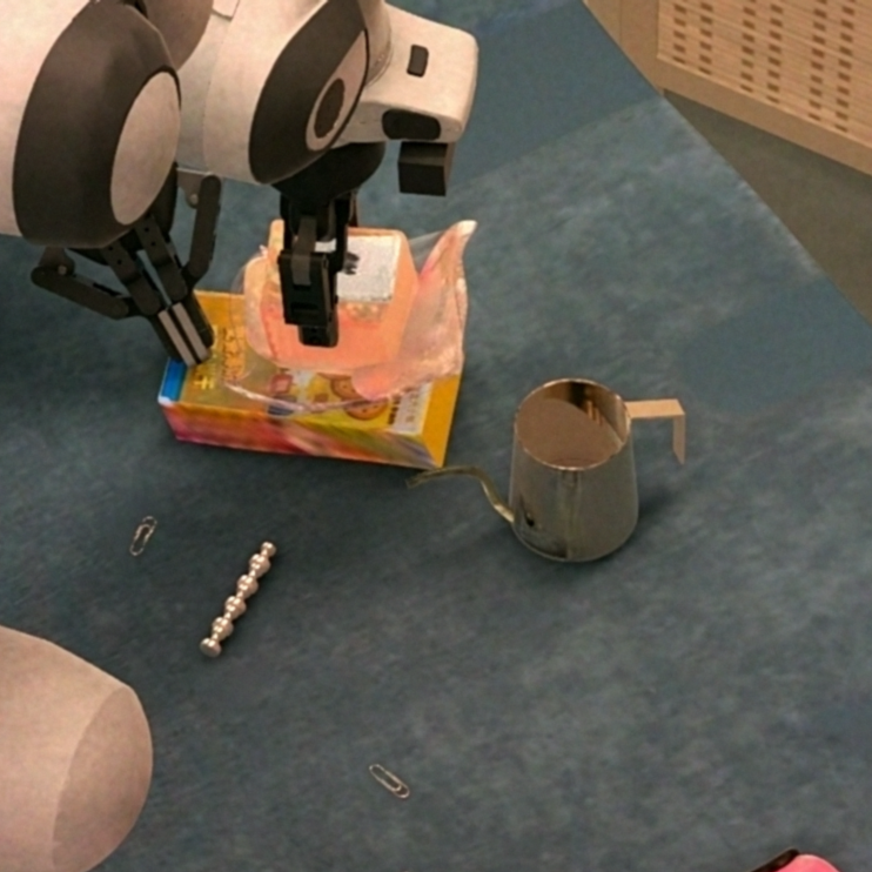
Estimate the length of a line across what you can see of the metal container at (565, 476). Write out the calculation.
True size ≈ 9.9 cm
Opposite edges: (518, 409), (616, 548)
Size in pixels = sqrt((616 - 518)^2 + (548 - 409)^2) = 170 px
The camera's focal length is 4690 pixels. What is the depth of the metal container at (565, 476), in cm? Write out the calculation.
Depth = focal length * true size / size in pixels = 4690 * 9.9 / 170 = 273.1 cm
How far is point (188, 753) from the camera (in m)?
2.59
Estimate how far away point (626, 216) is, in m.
2.83
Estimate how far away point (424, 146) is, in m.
2.49
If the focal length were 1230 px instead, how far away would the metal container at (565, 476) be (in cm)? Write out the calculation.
Depth = focal length * true size / size in pixels = 1230 * 9.9 / 170 = 71.6 cm
